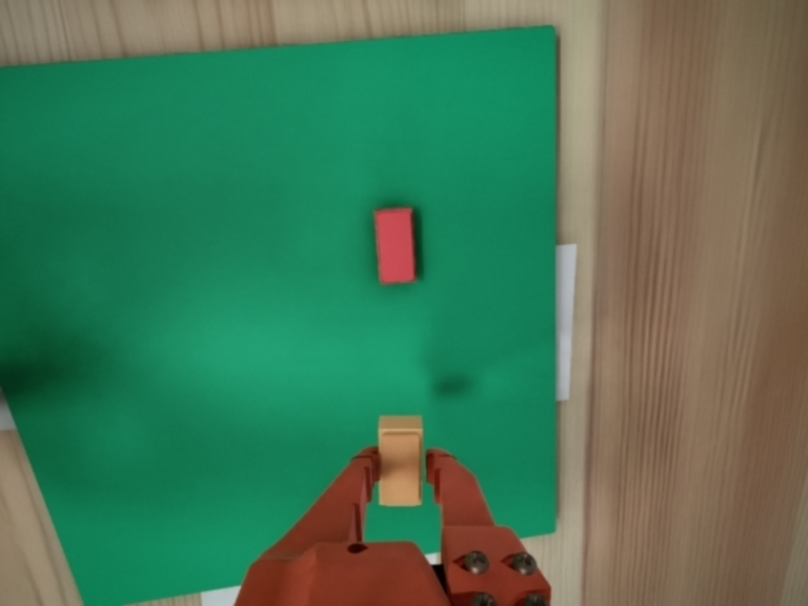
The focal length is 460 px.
what is distance of the red toy brick near column 398, row 235 to the camera
(Unit: m) Digits only.
0.192
Give me the side offset to the red toy brick near column 398, row 235, measured from the fingertips. (Unit: m) Digits only. Positive means right.
-0.010
Give the up/down error between the gripper's forward axis and the red toy brick near column 398, row 235, measured in the wrist camera view. (Unit: m) Digits only. Count up as positive.
0.079
